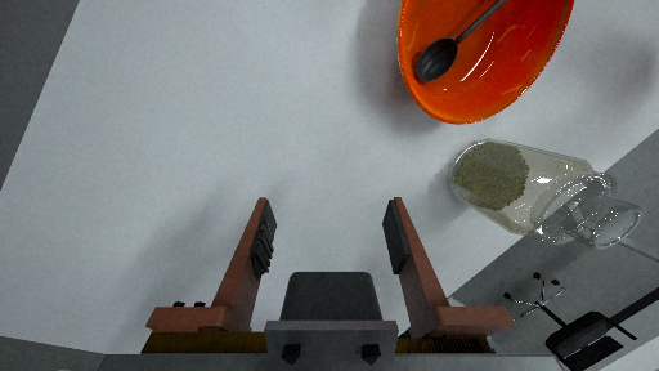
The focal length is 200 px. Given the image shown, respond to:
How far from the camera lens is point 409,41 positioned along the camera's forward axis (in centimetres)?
24.8

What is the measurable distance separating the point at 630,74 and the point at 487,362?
59.7 cm

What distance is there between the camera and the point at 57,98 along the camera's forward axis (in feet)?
0.730

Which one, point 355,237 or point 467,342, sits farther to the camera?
point 355,237

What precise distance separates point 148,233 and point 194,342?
1.082ft

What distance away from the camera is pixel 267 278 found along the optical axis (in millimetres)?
389

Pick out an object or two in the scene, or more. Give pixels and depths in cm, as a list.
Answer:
- black scoop (440,48): 25.2 cm
- clear jar lid (556,224): 23.9 cm

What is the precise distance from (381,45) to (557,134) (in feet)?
1.249

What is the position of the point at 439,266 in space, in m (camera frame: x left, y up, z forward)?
(-0.256, -0.187, 0.471)

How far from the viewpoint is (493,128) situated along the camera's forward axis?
341 mm

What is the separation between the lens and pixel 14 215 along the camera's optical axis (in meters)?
0.263

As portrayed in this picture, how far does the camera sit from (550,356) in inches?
2.50

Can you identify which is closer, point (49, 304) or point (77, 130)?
point (77, 130)

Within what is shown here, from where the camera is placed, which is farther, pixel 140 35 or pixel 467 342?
pixel 140 35

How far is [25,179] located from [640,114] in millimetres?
987

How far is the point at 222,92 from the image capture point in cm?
24.8

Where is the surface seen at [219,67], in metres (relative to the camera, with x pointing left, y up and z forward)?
(0.129, 0.138, 0.237)

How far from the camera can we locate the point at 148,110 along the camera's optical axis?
0.242 metres
